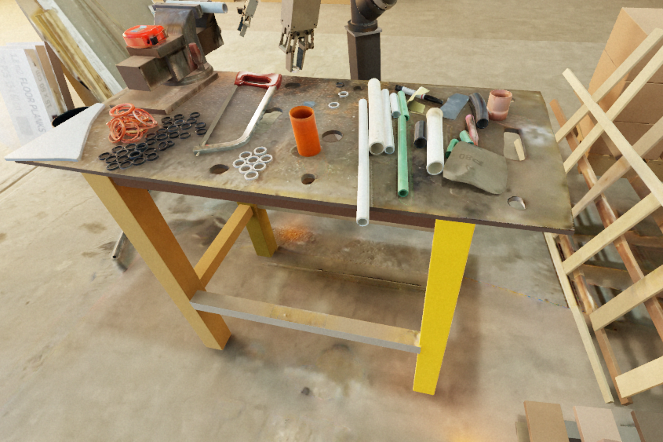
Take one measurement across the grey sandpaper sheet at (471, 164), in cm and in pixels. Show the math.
Physical span ~ 11.8 cm
Endpoints: (448, 157), (507, 177)
Span in pixels = sqrt((507 - 448)**2 + (177 - 157)**2) = 62 px
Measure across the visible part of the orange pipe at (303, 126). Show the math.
Physical span ~ 10.2 cm
Endpoints: (299, 106), (311, 156)
Span in pixels = sqrt((311 - 299)**2 + (156 - 106)**2) = 51 px
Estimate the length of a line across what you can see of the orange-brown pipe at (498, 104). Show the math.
Physical span ~ 7.5 cm
Endpoints: (494, 120), (502, 89)
Span in pixels = sqrt((502 - 494)**2 + (120 - 89)**2) = 32 px
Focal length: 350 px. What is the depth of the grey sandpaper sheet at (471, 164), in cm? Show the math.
Distance = focal length * physical span / span in pixels = 350 * 11.8 / 62 = 66.6 cm
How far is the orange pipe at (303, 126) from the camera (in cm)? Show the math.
Distance = focal length * physical span / span in pixels = 350 * 10.2 / 51 = 70.0 cm
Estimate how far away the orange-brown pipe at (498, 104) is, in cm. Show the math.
Distance = focal length * physical span / span in pixels = 350 * 7.5 / 32 = 82.0 cm
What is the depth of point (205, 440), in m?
1.070
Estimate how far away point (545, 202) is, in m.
0.618
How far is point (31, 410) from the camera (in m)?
1.148
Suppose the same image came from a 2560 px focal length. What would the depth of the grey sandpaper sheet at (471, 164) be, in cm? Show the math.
Distance = focal length * physical span / span in pixels = 2560 * 11.8 / 62 = 487.2 cm
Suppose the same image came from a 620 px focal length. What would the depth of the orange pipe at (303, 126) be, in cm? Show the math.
Distance = focal length * physical span / span in pixels = 620 * 10.2 / 51 = 124.0 cm
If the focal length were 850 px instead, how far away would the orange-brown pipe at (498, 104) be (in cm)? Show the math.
Distance = focal length * physical span / span in pixels = 850 * 7.5 / 32 = 199.2 cm
